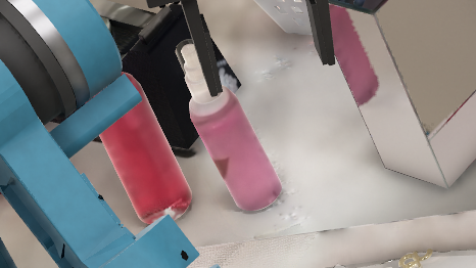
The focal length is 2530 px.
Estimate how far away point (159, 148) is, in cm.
166.3
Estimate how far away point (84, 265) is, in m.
0.91
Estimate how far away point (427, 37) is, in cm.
157.6
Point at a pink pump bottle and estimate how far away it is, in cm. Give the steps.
Position in the image: (249, 190)
Edge pixels: (213, 160), (257, 137)
Size in pixels = √((257 - 213)² + (160 - 137)²) = 50 px
Physical size ≈ 3.3 cm
Depth = focal length × physical size / size in pixels = 2530 × 3.3 / 50 = 167.0 cm
